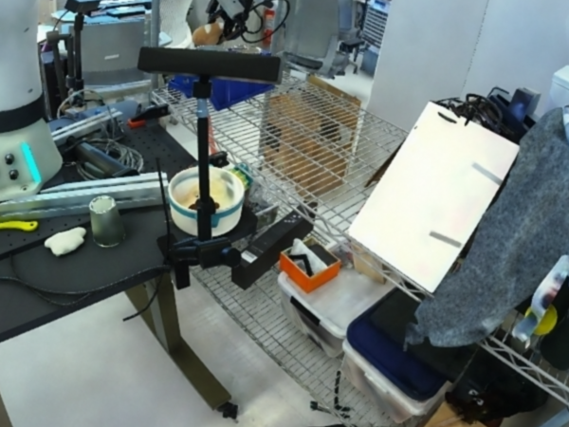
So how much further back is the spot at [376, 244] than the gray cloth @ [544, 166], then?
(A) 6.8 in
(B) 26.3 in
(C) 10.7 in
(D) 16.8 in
A
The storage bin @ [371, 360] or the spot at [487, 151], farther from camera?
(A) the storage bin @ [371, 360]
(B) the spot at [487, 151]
A
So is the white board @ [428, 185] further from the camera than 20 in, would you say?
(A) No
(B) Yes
B
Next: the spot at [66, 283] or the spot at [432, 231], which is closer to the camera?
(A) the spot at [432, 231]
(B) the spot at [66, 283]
B
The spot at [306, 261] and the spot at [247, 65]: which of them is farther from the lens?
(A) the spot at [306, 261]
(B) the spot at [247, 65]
A
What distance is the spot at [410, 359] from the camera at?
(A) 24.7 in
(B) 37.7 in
B
